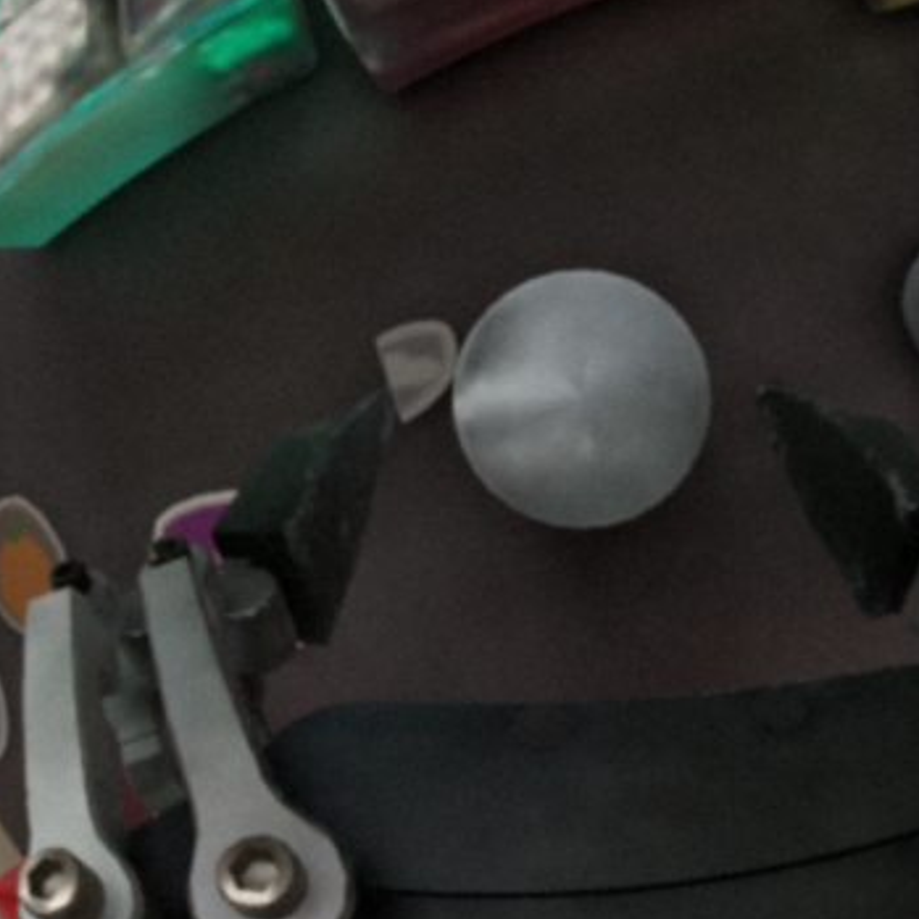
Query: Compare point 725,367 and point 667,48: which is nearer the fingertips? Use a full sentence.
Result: When point 725,367 and point 667,48 are compared by distance to the fingertips, the closer is point 725,367.
